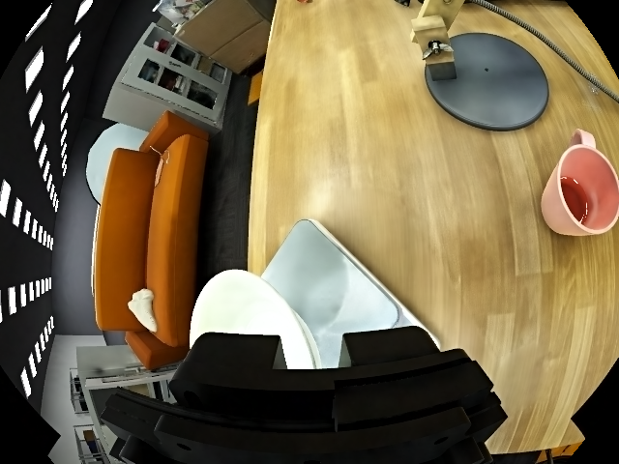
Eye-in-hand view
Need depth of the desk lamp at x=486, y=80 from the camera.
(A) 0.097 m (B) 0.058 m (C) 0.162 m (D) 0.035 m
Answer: (C)
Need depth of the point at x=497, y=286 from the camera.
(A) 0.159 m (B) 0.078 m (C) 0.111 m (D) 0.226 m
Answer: (A)
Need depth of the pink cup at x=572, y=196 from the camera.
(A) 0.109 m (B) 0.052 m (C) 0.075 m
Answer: (A)
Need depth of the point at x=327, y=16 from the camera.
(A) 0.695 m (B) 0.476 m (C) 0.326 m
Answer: (C)
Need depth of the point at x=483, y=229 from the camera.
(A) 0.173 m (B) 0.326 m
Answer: (A)
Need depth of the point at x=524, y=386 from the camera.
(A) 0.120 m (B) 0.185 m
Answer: (A)
